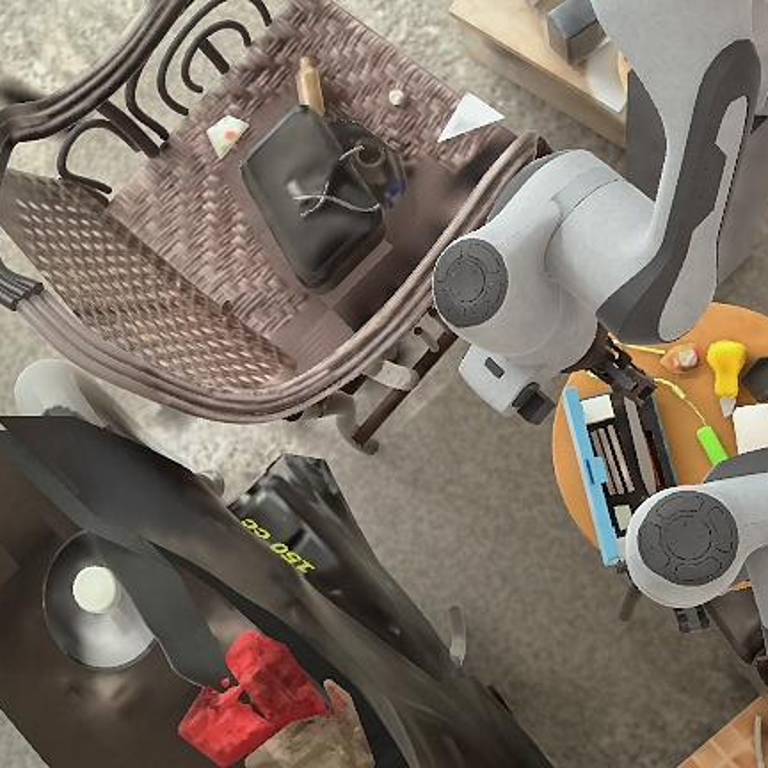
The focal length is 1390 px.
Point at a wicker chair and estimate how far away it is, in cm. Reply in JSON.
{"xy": [125, 264], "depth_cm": 193.2}
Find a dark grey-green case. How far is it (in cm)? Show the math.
Pixel: (329, 255)
Edge pixels: (264, 133), (376, 245)
Span in pixels = sqrt((376 - 264)**2 + (245 - 133)**2) = 158 px
Actual span ~ 23.2 cm
Depth = focal length * actual span / span in pixels = 1390 * 23.2 / 158 = 204.1 cm
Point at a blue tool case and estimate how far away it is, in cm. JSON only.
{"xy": [592, 472], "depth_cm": 140.0}
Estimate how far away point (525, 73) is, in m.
2.34
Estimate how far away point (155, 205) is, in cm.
214.1
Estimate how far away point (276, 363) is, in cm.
186.1
